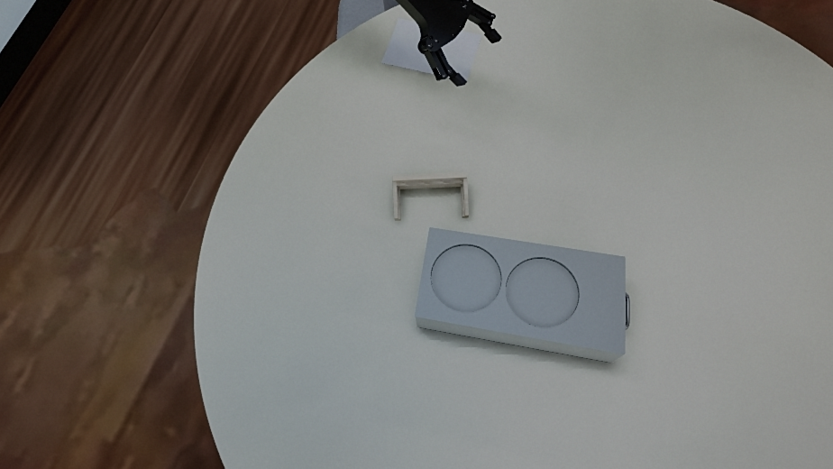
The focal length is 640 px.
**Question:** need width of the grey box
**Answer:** 0.133 m

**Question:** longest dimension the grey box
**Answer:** 0.254 m

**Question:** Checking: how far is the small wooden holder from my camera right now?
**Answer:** 0.896 m

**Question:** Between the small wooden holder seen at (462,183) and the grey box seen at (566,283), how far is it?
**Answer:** 0.200 m

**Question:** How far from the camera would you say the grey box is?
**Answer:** 0.792 m

